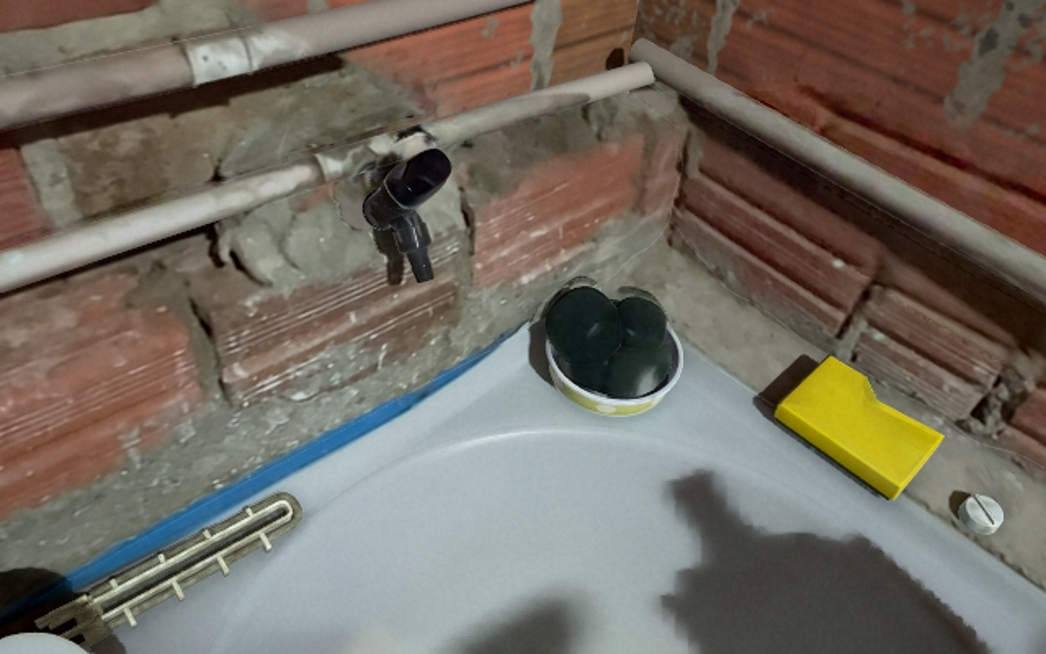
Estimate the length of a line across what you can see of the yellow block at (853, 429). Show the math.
True span ≈ 6.1 cm
Endpoints: (832, 460), (876, 399)
Span in the image = √((876 - 832)² + (460 - 399)²) = 75 px
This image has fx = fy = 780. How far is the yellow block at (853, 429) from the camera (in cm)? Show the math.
Distance from the camera = focal length · true span / span in the image = 780 · 6.1 / 75 = 63.4 cm
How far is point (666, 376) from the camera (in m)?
0.668
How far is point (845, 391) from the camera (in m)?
0.619
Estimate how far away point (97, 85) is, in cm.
39.2
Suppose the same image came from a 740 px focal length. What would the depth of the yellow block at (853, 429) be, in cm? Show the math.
Distance from the camera = focal length · true span / span in the image = 740 · 6.1 / 75 = 60.2 cm
